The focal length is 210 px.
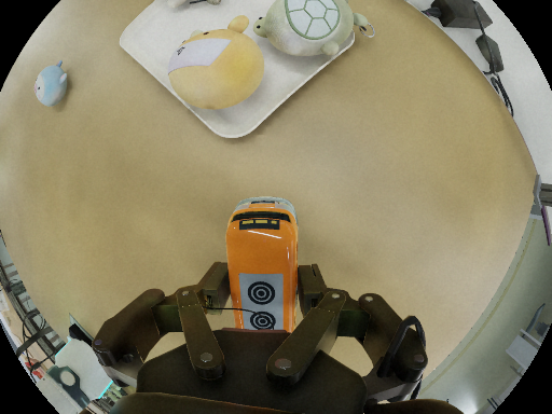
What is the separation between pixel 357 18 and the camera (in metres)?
0.15

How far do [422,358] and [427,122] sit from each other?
0.896 ft

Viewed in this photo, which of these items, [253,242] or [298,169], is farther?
[298,169]

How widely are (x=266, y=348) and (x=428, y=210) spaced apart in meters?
0.26

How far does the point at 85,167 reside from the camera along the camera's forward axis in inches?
8.89

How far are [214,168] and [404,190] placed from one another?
228 millimetres

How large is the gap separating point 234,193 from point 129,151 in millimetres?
161

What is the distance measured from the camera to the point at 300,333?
0.07 m

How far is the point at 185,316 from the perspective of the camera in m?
0.08

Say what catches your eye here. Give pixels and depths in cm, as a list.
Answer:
- turtle plush toy (309, 17): 13.1 cm
- round plush toy (197, 70): 13.0 cm

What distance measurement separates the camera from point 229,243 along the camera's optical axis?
12.3 cm

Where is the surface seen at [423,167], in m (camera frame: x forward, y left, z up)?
(0.213, -0.188, 0.050)

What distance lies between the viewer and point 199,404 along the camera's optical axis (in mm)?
23

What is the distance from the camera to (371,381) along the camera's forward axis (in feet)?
0.17

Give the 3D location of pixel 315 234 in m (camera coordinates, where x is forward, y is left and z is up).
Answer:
(0.228, -0.044, -0.031)

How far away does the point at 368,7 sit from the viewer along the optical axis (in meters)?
0.18

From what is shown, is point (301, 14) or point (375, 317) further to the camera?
point (301, 14)

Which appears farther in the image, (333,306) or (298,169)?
(298,169)
